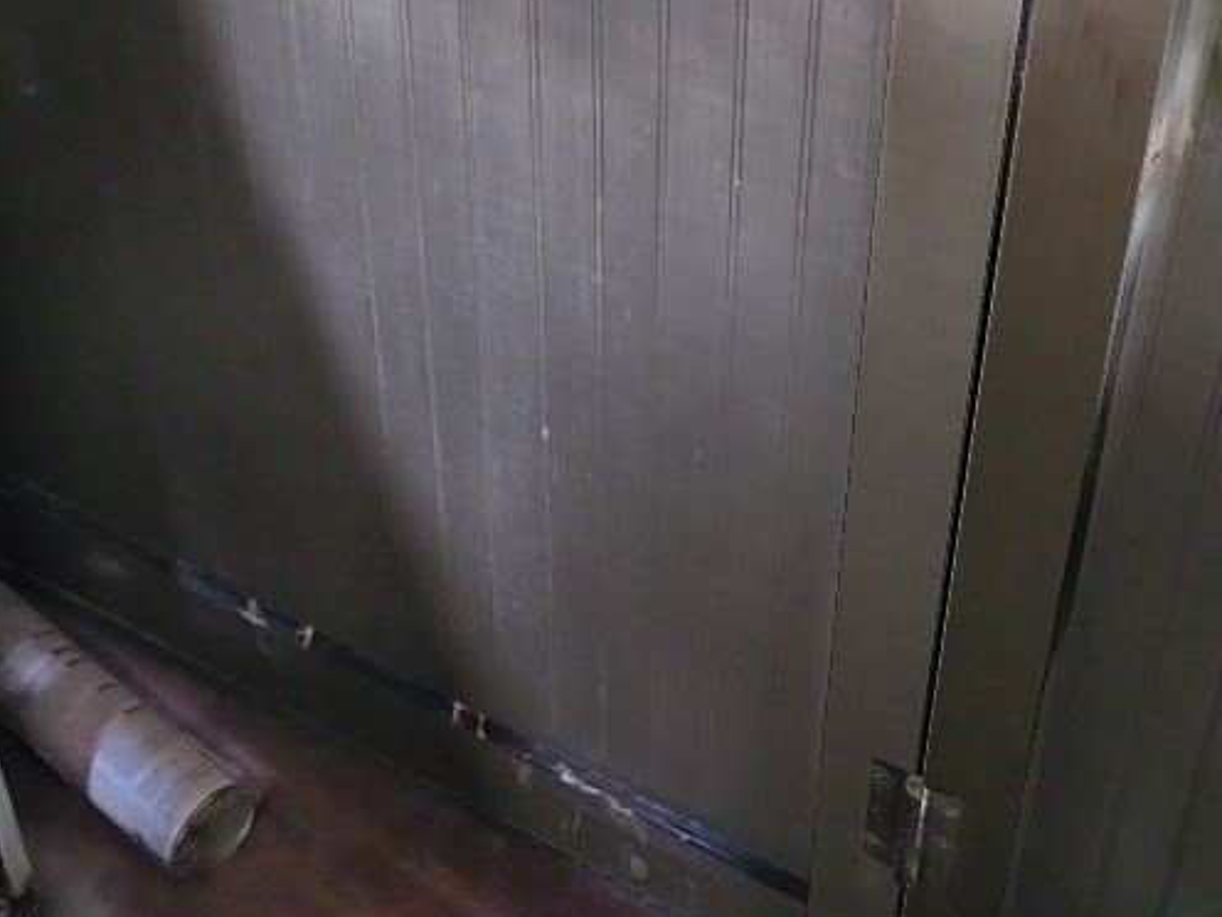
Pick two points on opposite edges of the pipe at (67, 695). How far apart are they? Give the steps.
Physical size ≈ 6.0 cm
Edge pixels: (27, 744), (96, 663)
Size in the image = √((96 - 27)² + (744 - 663)²) = 106 px
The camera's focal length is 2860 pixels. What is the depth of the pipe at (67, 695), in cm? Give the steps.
Depth = focal length × physical size / size in the image = 2860 × 6.0 / 106 = 161.9 cm
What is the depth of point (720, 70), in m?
1.103
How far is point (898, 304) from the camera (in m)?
1.102
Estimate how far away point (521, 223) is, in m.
1.240
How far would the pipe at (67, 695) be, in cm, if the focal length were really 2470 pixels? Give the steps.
Depth = focal length × physical size / size in the image = 2470 × 6.0 / 106 = 139.8 cm
